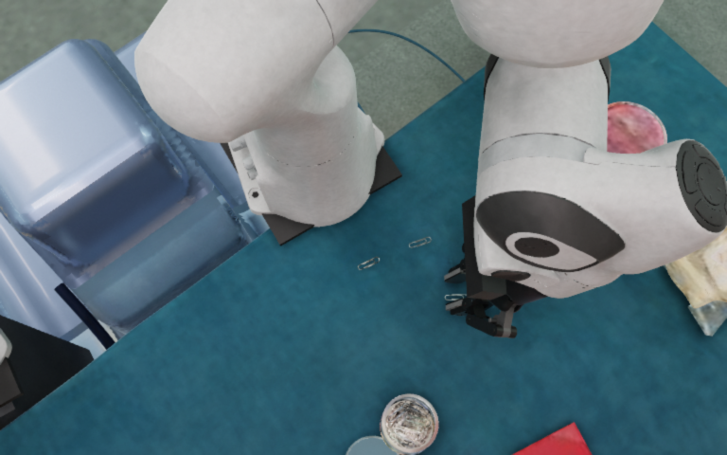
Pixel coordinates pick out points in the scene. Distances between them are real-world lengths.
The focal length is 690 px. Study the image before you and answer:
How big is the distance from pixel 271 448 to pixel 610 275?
40.4 cm

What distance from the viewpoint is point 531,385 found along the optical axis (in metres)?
0.761

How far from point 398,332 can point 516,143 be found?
345 millimetres

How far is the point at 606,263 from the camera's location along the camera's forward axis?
1.777 feet

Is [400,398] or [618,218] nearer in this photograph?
[618,218]

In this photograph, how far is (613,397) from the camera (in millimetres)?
754

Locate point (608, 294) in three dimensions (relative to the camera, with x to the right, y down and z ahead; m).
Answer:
(0.280, 0.076, 0.791)

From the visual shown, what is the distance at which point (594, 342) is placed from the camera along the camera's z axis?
2.539 ft

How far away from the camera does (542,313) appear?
2.579 ft

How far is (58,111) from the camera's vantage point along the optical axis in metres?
0.855

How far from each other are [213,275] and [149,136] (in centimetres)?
19.3

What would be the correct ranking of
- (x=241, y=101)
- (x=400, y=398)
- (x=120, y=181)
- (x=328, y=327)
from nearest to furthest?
(x=241, y=101) < (x=400, y=398) < (x=328, y=327) < (x=120, y=181)

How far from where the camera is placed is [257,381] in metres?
0.770

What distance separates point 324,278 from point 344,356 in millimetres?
94

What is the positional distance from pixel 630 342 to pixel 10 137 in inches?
30.39

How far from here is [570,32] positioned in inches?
11.66

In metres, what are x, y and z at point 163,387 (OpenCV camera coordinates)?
(-0.224, 0.178, 0.771)

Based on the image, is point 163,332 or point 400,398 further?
point 163,332

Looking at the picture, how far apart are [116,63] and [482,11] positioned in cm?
79.2

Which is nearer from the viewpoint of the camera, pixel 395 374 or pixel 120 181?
pixel 395 374

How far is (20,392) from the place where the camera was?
2.518ft

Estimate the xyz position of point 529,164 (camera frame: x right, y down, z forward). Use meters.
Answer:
(0.117, -0.044, 0.485)

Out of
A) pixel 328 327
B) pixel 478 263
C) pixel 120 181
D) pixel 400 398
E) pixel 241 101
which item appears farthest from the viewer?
pixel 120 181
